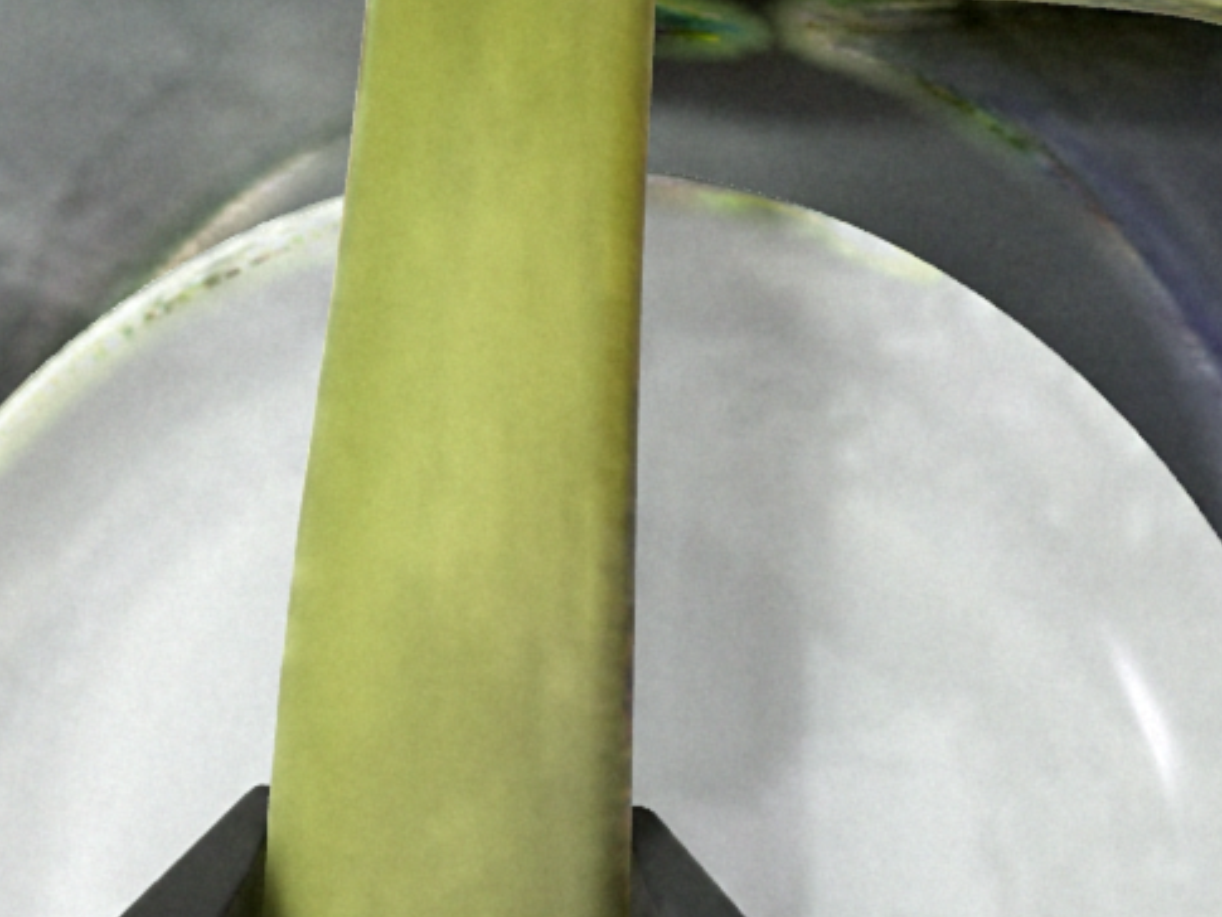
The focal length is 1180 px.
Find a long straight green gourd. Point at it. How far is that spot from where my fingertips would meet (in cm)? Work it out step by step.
Where the fingertips would meet: pixel (449, 851), depth ≈ 10.6 cm
Long straight green gourd: pixel (399, 701), depth ≈ 8.6 cm
Ahead = object depth − fingertip depth = 8.6 − 10.6 = -2.0 cm
Right of the fingertips ≈ -0.3 cm
Down from the fingertips ≈ -2.0 cm
Distance = √(ahead² + right² + down²) = √((-2.0)² + (-0.3)² + (-2.0)²) = 2.8 cm
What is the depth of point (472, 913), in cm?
8.2
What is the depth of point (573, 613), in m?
0.089
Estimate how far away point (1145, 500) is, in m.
0.164
